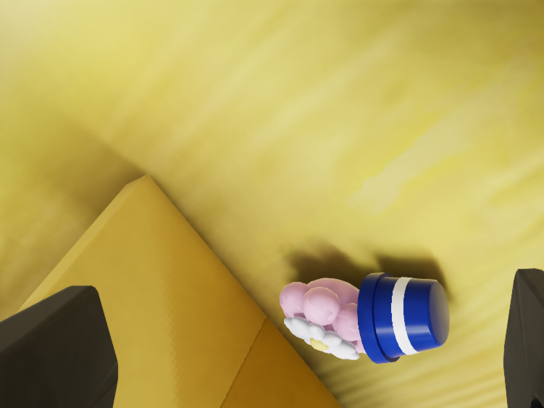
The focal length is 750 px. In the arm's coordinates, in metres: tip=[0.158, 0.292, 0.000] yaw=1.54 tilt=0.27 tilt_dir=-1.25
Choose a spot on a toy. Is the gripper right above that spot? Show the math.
Toy: pixel (418, 313)
Where the gripper would land: (437, 29)
Error right in the picture ≈ 0.003 m
Error up in the picture ≈ -0.062 m
Picture right, in the arm's axes = (cos(yaw), sin(yaw)) = (cos(1.54), sin(1.54)) = (0.031, 1.000)
Picture up, in the arm's axes = (-sin(yaw), cos(yaw)) = (-1.000, 0.031)
Move = error right × picture right + error up × picture up = 0.003 × (0.031, 1.000) + (-0.062) × (-1.000, 0.031) = (0.062, 0.001) m
New position = tip + move = (0.158, 0.292) + (0.062, 0.001) = (0.220, 0.293) m
Distance to move = √(0.062² + 0.001²) = 0.062 m
Lined up (within 0.02 m)? 0.062 ≥ 0.02, so no
